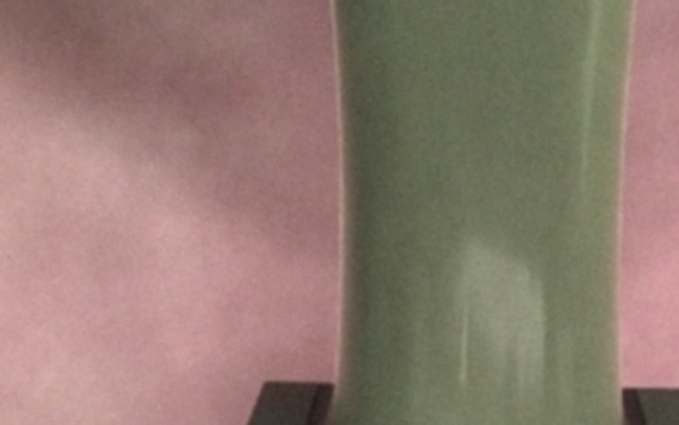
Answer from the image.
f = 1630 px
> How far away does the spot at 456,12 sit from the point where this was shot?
Roughly 0.117 metres
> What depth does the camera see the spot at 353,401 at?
Roughly 0.130 metres
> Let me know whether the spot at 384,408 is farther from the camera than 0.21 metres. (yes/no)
No
